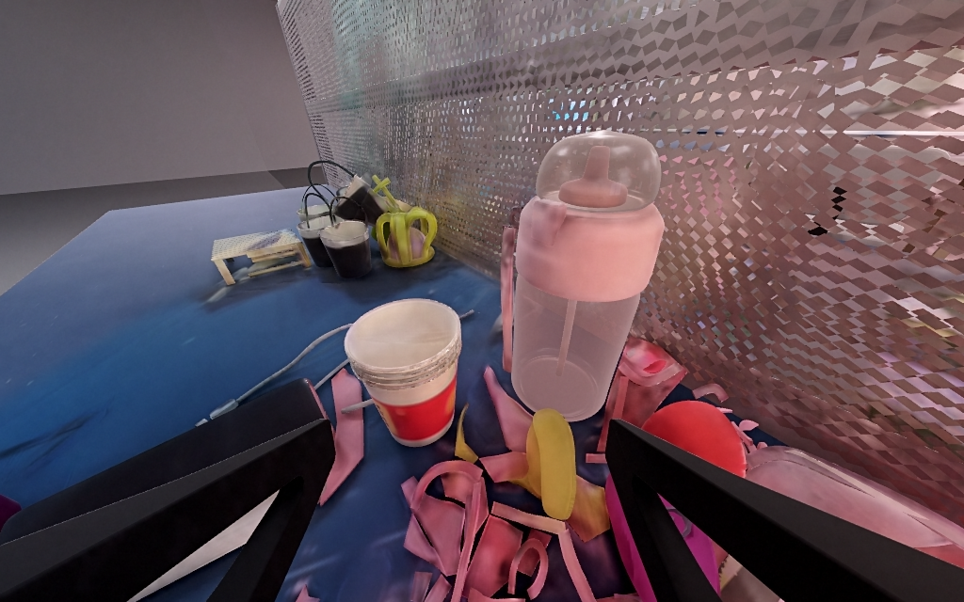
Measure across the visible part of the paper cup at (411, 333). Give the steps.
Physical size ≈ 7.3 cm
Opposite edges: (344, 347), (460, 324)
Size in pixels = sqrt((460 - 344)^2 + (347 - 324)^2) = 118 px
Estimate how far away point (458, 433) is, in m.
0.209
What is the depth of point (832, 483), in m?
0.140
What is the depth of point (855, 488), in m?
0.135
